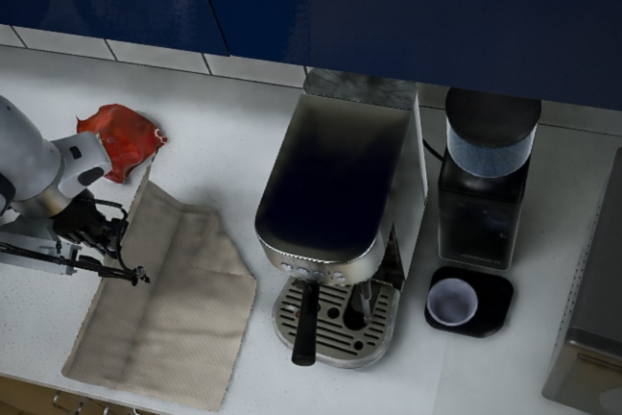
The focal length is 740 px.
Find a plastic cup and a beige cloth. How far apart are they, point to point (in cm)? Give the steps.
Plastic cup: at (448, 306), depth ~ 116.1 cm
Beige cloth: at (136, 343), depth ~ 119.1 cm
Offset across the image ~ 50.0 cm
Depth offset = 119.1 - 116.1 = 3.0 cm
Distance = sqrt(offset across the image**2 + depth offset**2) = sqrt(50.0**2 + 3.0**2) = 50.1 cm
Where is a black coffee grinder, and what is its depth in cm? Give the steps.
Pixel: (470, 224)
Opposite edges: (437, 181), (523, 197)
Span in pixels = sqrt((523 - 437)**2 + (197 - 181)**2) = 87 px
True span ~ 11.6 cm
Depth = focal length * true span / span in pixels = 740 * 11.6 / 87 = 98.7 cm
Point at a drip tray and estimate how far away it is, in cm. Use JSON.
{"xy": [365, 362], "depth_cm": 110.6}
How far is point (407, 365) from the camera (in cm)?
114.0
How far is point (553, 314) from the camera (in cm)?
115.8
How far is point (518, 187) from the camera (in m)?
0.99
